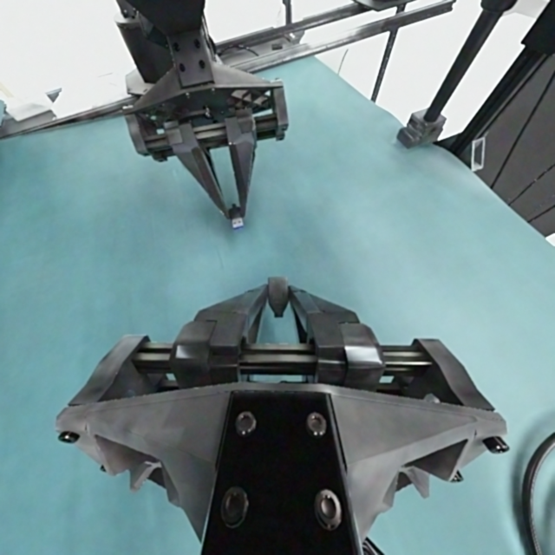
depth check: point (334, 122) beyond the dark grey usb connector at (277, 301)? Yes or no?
Yes
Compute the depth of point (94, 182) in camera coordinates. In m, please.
0.317
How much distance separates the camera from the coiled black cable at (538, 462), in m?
0.132
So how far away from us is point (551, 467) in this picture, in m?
0.137
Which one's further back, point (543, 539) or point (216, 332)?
point (543, 539)
